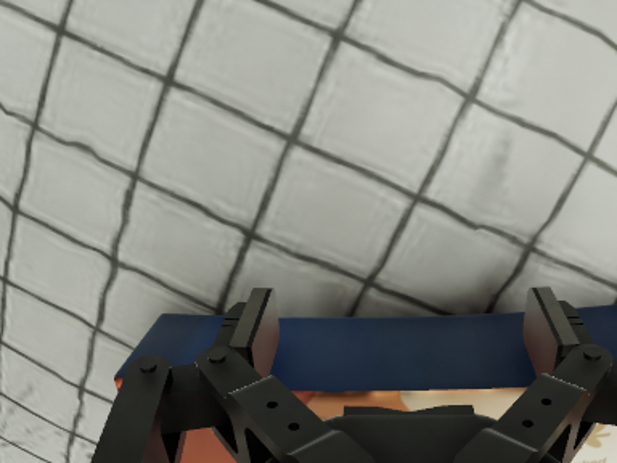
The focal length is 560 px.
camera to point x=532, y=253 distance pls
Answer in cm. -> 19.6
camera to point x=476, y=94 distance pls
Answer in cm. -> 17.5
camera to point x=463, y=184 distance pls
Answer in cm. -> 18.8
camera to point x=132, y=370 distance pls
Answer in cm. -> 14.4
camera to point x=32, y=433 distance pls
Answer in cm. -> 27.2
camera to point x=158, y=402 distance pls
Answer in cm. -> 13.2
